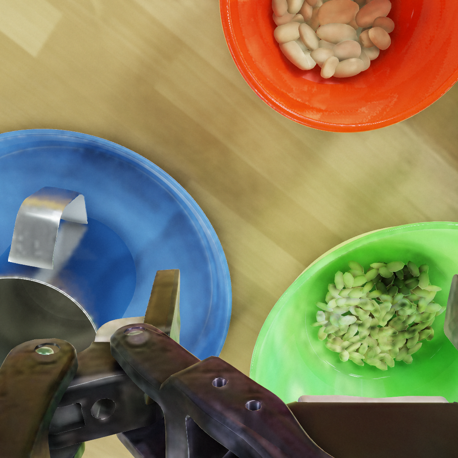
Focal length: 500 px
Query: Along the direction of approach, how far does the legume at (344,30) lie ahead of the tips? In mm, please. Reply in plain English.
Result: The axial distance from the jaws to the legume at (344,30) is 100 millimetres.
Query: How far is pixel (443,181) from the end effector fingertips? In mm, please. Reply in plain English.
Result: Distance from the claw tips to pixel (443,181) is estimated at 144 millimetres.
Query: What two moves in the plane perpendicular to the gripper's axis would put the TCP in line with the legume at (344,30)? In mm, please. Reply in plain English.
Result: To center the legume at (344,30) on the tool axis, the gripper moves 29 millimetres right and 84 millimetres up.
